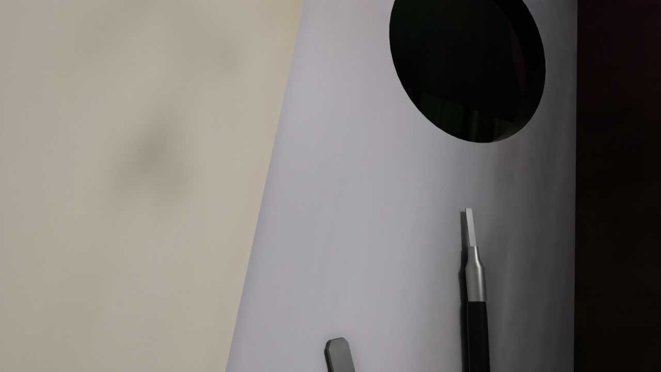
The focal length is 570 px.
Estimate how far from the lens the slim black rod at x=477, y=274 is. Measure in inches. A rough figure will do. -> approx. 9 in
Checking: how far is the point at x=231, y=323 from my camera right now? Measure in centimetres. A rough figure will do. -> approx. 15 cm
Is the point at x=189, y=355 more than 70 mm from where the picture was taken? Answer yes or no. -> yes
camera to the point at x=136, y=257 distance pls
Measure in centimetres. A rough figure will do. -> approx. 11 cm
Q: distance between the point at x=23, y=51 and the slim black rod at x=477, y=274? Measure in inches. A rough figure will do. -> approx. 7 in
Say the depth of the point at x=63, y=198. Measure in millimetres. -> approx. 95 mm
